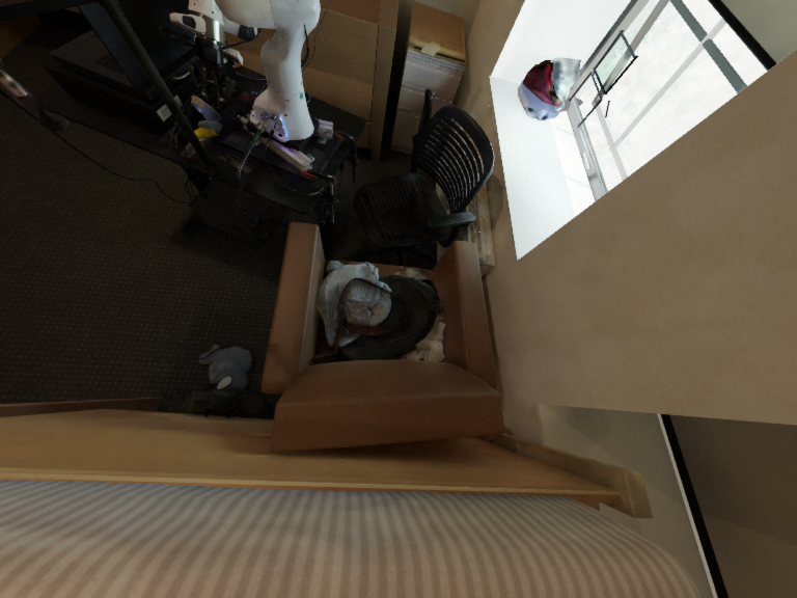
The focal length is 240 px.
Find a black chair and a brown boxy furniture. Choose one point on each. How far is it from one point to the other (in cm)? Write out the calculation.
Black chair: pixel (396, 218), depth ≈ 136.6 cm
Brown boxy furniture: pixel (315, 404), depth ≈ 57.4 cm
Offset across the image ≈ 73.3 cm
Depth offset = 136.6 - 57.4 = 79.2 cm
Total distance = √(offset across the image² + depth offset²) = √(73.3² + 79.2²) = 107.9 cm
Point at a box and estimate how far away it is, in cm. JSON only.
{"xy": [118, 103], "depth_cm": 81.5}
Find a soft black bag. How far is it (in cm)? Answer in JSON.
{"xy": [419, 293], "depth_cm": 102.4}
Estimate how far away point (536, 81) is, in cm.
126.3
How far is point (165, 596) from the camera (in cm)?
21.0
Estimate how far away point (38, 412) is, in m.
0.727
